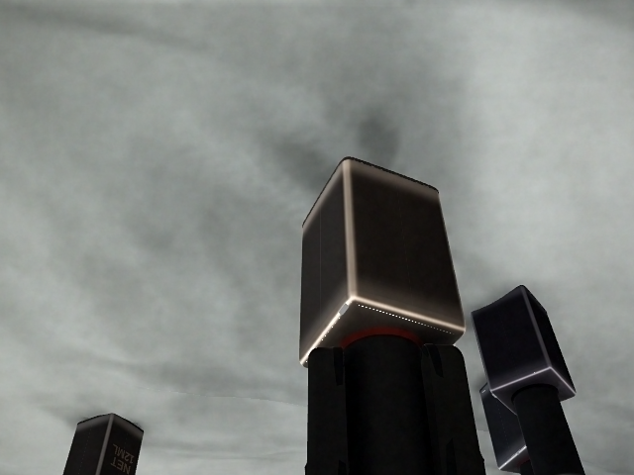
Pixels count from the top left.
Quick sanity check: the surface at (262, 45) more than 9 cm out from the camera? yes
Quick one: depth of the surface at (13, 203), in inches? 8.9 in
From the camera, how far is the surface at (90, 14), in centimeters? 17.5 cm
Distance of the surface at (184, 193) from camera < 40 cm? yes
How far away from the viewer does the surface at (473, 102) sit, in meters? 0.202 m
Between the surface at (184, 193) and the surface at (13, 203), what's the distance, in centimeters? 6.3 cm
